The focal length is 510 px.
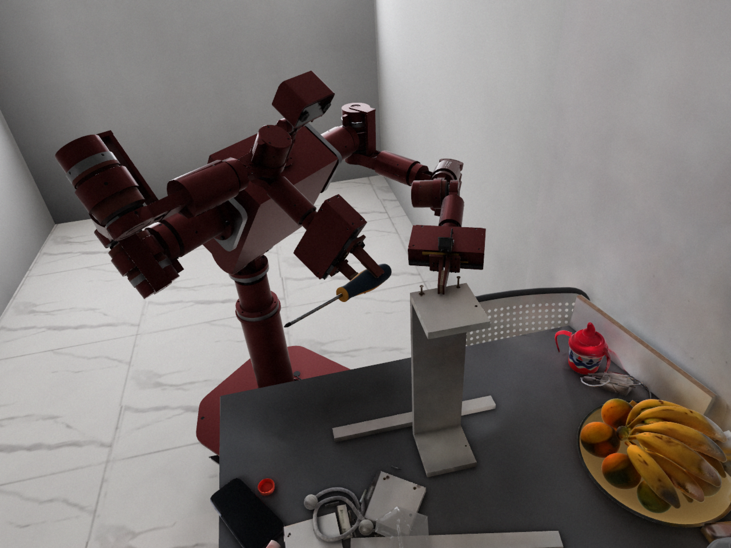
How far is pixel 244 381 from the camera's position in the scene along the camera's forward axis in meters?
2.024

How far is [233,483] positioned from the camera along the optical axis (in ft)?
3.518

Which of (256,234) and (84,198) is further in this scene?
(256,234)

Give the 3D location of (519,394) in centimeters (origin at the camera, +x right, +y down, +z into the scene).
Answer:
(37.1, 29.0, 122.9)

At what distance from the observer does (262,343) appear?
165.2cm

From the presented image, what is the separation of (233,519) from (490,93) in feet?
5.320

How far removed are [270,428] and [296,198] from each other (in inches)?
22.78

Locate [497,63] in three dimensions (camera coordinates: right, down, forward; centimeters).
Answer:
(46.4, -74.1, 179.1)

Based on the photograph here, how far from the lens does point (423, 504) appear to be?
1.018 meters

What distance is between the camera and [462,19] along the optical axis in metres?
2.024

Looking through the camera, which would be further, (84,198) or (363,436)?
(363,436)

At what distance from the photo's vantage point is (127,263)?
999 millimetres

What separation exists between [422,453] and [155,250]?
700 millimetres

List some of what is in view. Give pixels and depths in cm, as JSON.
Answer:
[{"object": "off-white c-shaped stand", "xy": [437, 330], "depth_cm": 83.7}, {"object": "off-white slat", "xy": [400, 420], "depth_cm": 117.2}, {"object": "black phone", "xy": [242, 507], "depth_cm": 102.7}, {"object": "red sippy cup", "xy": [587, 365], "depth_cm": 124.0}]

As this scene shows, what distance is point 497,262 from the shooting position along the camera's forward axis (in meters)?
2.107

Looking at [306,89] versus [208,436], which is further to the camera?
[208,436]

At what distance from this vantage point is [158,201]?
747mm

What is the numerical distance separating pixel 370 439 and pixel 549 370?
48.8 cm
